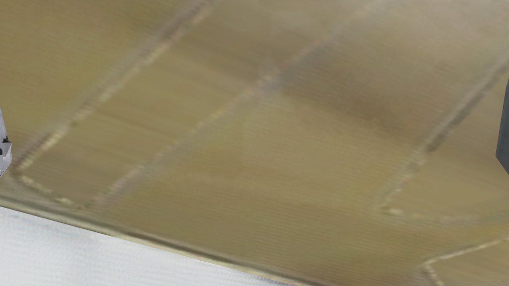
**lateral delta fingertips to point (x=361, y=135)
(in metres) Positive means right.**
+0.034

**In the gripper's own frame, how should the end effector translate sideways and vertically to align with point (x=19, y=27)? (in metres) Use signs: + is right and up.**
-0.062, -0.011

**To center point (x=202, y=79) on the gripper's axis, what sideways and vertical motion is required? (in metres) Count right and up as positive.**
-0.015, -0.028

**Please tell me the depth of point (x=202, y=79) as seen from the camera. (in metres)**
0.166

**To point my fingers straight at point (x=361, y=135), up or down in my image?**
down

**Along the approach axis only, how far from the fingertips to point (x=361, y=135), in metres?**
0.073

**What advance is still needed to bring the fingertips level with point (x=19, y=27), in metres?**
0.064

